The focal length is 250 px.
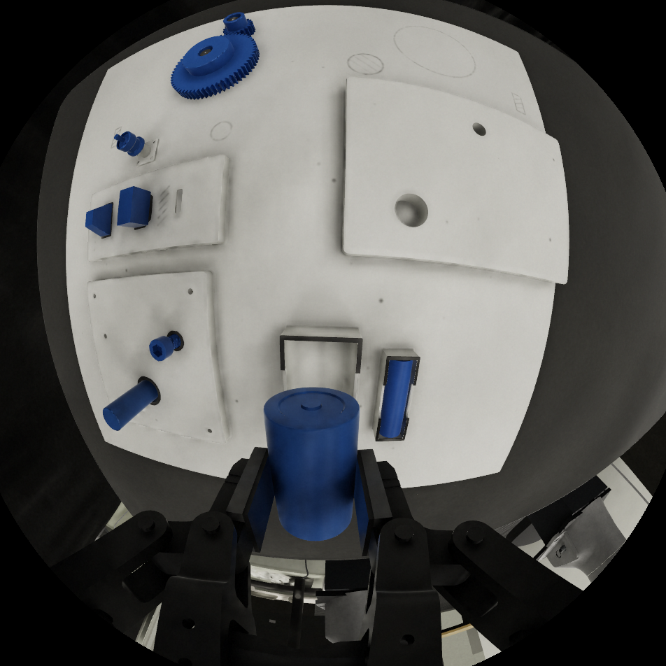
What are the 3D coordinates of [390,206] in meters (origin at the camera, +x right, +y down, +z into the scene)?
(0.027, -0.059, 0.106)

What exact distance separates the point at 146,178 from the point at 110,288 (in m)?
0.074

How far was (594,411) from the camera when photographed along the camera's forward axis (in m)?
0.167

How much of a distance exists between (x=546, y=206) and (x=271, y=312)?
0.592 ft

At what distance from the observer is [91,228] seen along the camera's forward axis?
0.095 metres

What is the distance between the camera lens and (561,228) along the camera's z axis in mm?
104

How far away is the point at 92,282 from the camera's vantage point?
117 millimetres

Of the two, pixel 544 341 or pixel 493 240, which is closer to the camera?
pixel 493 240

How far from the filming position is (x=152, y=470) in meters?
0.179

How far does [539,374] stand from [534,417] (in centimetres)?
4.3

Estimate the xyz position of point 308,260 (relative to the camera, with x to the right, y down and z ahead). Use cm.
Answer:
(-1.2, -3.7, 12.6)

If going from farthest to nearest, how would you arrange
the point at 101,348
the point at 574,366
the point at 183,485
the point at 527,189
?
the point at 183,485 > the point at 574,366 > the point at 101,348 > the point at 527,189

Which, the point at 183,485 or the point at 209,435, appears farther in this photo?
the point at 183,485

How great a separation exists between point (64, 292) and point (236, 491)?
0.241 metres

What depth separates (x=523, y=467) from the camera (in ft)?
0.589

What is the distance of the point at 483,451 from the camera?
16.1 centimetres

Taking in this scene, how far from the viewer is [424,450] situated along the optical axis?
6.21 inches
